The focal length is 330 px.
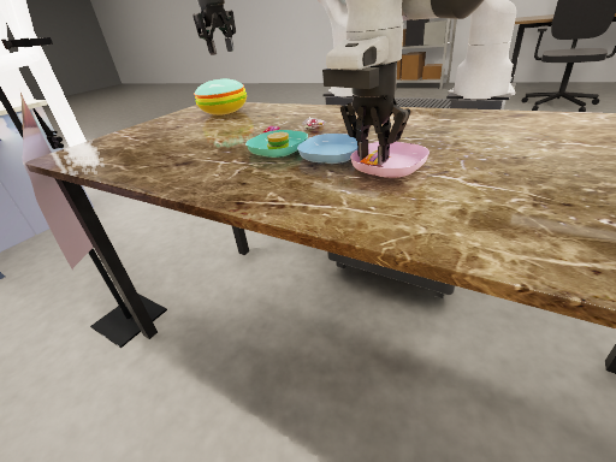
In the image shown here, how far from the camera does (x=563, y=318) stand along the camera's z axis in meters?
1.180

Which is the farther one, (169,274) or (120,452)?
(169,274)

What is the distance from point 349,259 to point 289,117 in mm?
658

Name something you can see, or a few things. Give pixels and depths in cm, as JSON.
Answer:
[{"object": "small pink dish", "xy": [398, 153], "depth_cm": 66.9}, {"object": "small blue dish", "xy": [320, 149], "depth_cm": 73.8}, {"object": "small green dish", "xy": [260, 144], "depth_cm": 80.6}]

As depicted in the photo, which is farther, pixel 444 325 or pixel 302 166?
pixel 444 325

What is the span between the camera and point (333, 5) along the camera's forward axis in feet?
3.526

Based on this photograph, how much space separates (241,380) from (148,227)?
1.320 meters

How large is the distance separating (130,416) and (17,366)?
587mm

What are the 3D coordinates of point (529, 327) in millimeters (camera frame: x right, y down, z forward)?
(785, 343, 1161)

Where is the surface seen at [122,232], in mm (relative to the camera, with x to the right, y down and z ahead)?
(-1146, 11, 2022)

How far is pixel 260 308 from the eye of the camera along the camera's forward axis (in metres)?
1.370

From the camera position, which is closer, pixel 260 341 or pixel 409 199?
pixel 409 199

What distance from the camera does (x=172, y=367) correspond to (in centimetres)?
117.1

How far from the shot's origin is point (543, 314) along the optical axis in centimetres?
120.2

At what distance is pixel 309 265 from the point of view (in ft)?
5.169

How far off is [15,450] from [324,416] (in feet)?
3.057

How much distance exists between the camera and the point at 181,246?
6.006 feet

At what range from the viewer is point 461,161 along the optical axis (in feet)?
2.018
